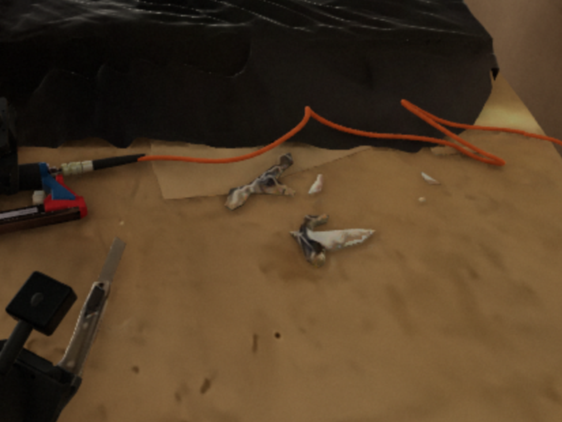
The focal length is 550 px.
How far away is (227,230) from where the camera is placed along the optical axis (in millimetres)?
802

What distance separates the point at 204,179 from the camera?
0.86m

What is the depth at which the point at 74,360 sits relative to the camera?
1.933 ft

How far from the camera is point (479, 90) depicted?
105.6 cm

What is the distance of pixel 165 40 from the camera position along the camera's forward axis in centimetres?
94.6

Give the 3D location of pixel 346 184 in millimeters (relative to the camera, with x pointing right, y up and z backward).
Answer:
(105, 44, -892)

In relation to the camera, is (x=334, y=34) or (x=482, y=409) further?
(x=334, y=34)

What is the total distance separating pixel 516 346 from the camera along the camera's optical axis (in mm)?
735

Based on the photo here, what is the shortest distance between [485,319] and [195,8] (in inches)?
29.90

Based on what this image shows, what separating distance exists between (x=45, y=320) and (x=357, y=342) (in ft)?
1.28

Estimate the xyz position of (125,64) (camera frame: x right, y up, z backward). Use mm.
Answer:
(-267, 253, -931)

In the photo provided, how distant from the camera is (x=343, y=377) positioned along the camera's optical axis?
2.225ft

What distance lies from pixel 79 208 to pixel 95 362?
0.742 ft

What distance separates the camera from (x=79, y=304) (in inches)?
27.51

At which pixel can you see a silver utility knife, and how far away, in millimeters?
(95, 304), 633 millimeters

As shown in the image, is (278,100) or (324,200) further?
(278,100)

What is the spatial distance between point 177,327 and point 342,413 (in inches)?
8.75

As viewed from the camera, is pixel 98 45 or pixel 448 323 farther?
pixel 98 45
